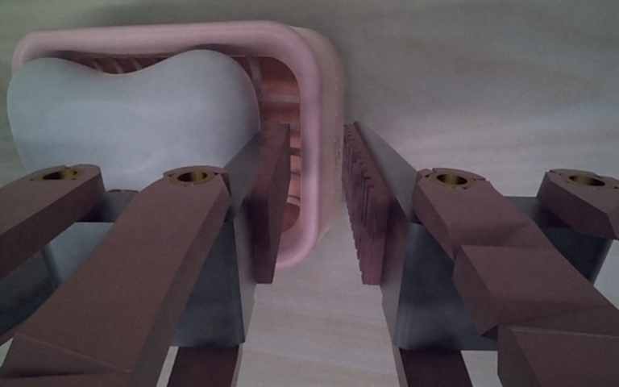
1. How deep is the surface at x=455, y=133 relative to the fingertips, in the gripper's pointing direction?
15 mm.
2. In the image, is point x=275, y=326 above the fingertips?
No.
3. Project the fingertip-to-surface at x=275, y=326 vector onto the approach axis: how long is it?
23 mm.
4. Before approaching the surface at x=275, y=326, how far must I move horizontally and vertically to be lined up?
20 mm to the left, then 99 mm down.
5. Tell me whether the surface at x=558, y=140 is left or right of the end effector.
Right.
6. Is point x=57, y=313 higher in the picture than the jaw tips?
No.
